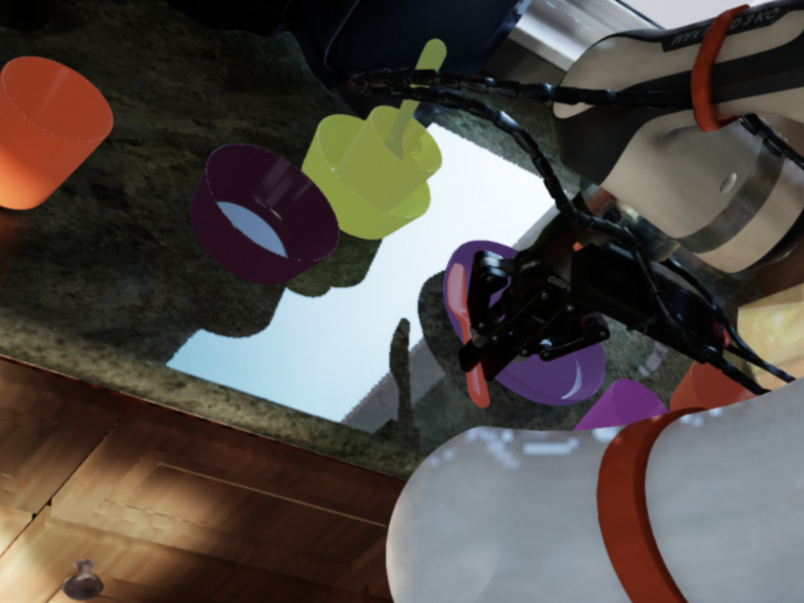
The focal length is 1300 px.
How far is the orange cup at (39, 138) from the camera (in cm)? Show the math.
True size ≈ 10.3 cm
Edges: (9, 208), (70, 68)
Size in the image = √((70 − 9)² + (208 − 68)²) = 153 px
Depth = focal length × true size / size in the image = 1300 × 10.3 / 153 = 87.5 cm
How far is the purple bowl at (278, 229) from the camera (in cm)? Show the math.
True size ≈ 11.5 cm
Edges: (205, 162), (310, 267)
Size in the image = √((310 − 205)² + (267 − 162)²) = 148 px
Depth = focal length × true size / size in the image = 1300 × 11.5 / 148 = 101.0 cm
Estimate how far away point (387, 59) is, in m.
1.291
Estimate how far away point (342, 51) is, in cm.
125.3
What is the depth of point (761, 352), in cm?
147.5
